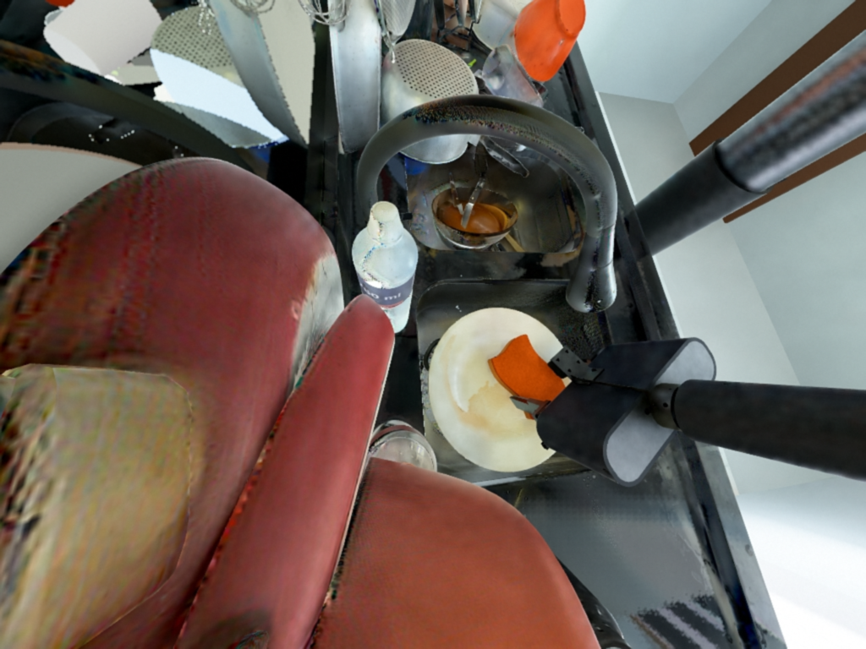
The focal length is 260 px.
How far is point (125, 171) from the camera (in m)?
0.074
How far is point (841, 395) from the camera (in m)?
0.134
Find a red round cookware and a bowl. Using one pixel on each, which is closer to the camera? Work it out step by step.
Red round cookware: at (273, 565), depth ≈ 4.8 cm
Bowl: at (492, 208), depth ≈ 62.8 cm
Depths: 4.8 < 62.8
Closer: red round cookware
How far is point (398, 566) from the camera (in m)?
0.064
